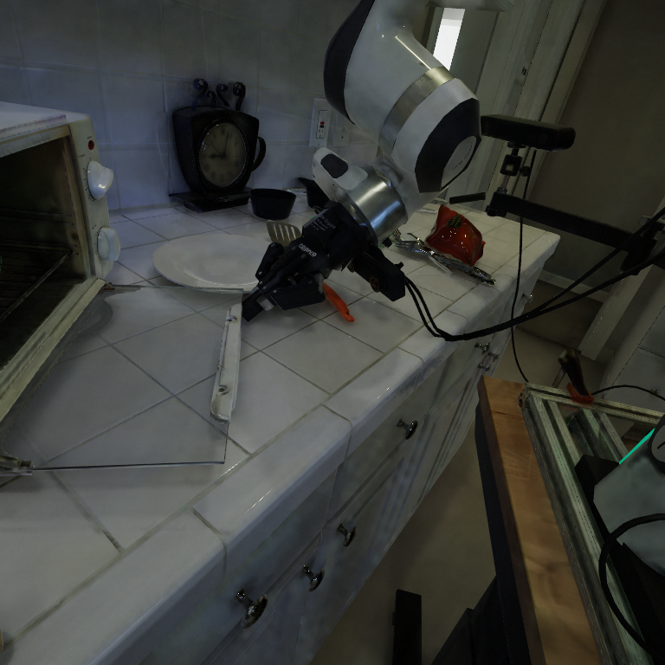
distance camera to the red snack bag located at <463, 242>:
0.789m
the black clock located at <222, 162> camera distance:
0.829m
the point at <69, 116> camera depth:
0.418m
farther object (the black container located at <283, 200> | the point at <437, 127>):
the black container located at <283, 200>
the point at <381, 576> depth estimate:
1.187m
z offset the point at <431, 631> from the point at <253, 193>:
0.198m
